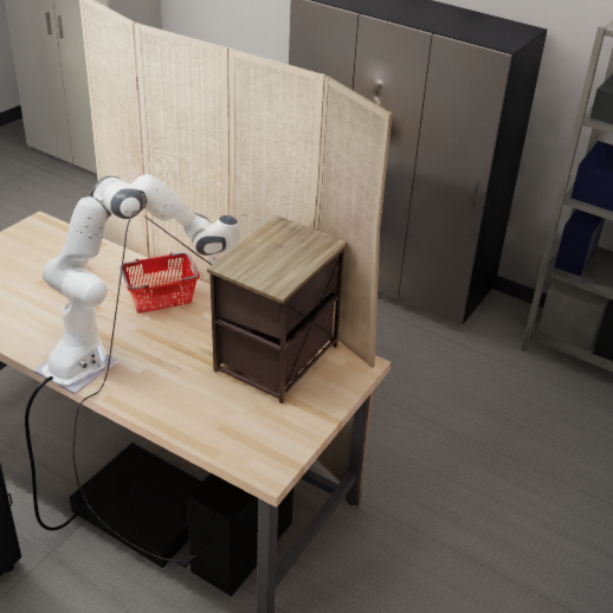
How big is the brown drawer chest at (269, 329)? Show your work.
True span ≈ 63.2 cm
Edges: (264, 392), (281, 216)
Span in pixels = sqrt((281 - 264)^2 + (392 - 216)^2) = 177 px
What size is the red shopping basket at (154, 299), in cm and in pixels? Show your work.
True span ≈ 27.4 cm
Edges: (126, 288), (198, 274)
Span in pixels = sqrt((198 - 126)^2 + (288 - 274)^2) = 73 px
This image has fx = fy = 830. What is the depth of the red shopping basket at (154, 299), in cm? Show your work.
Distance from the camera = focal length * true span / span in pixels = 830 * 27.4 / 73 = 311.5 cm
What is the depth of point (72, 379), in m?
2.871
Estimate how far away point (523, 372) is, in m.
4.337
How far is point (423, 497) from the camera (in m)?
3.586
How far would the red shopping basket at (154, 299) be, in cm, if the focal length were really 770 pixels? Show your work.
Distance from the camera = focal length * true span / span in pixels = 770 * 27.4 / 73 = 289.0 cm
